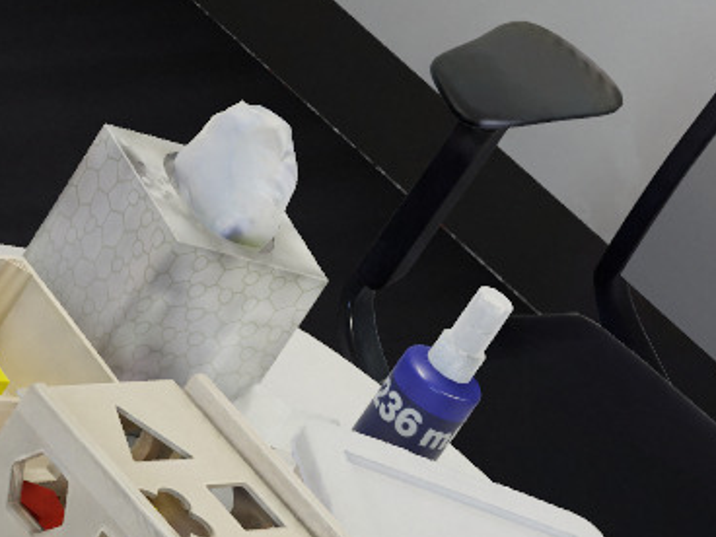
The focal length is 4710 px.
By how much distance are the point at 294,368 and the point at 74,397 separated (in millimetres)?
500

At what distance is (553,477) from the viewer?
11.134 feet

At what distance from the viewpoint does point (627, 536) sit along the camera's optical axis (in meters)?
3.386

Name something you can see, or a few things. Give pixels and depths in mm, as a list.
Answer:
- tissue [216, 164]: 2623 mm

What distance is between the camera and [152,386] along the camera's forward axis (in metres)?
2.444

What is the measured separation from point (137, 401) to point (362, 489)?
6.23 inches

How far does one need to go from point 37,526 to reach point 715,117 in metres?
1.261

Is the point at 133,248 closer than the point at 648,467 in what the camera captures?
Yes

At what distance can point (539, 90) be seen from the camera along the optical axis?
134.56 inches

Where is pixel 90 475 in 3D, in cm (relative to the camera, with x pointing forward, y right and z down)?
(232.4, -13.2, 10.2)

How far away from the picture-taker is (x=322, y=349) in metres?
2.919

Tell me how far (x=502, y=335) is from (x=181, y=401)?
1.091 metres

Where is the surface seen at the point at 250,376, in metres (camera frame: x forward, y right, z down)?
(2.692, -0.062, 0.062)

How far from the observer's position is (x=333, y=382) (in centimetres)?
289.0

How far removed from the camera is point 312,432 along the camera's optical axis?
252.3 centimetres

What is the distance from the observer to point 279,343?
268.6cm

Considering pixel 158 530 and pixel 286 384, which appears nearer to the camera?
pixel 158 530

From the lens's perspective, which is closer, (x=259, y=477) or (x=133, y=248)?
(x=259, y=477)
